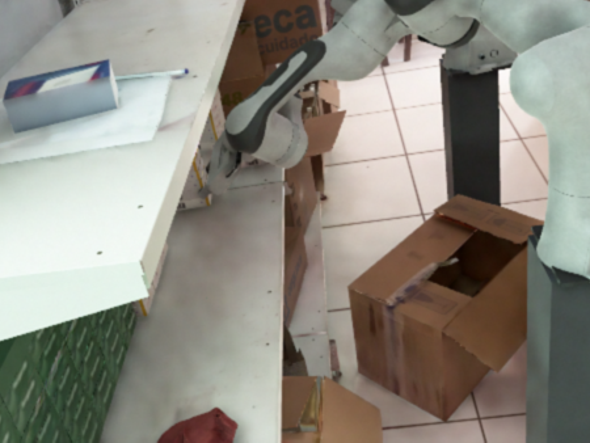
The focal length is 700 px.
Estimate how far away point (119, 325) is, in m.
1.137
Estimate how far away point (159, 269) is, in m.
1.329
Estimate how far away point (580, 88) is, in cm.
95.2
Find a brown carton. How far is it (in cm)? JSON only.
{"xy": [445, 357], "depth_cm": 159.3}
